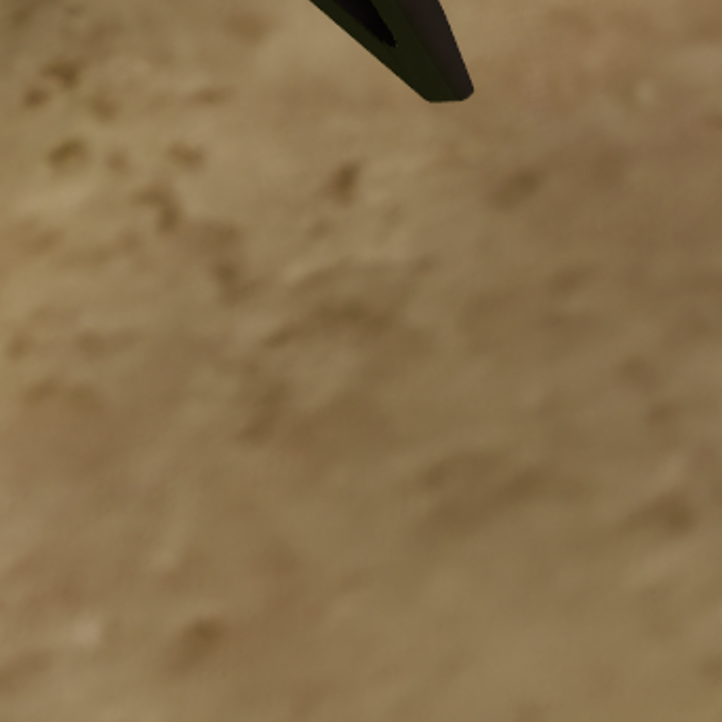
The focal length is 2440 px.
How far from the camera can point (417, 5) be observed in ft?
1.407

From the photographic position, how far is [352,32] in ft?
1.484

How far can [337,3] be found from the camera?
44.7cm

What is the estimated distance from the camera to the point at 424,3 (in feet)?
1.410

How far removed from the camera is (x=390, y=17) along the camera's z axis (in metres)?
0.434
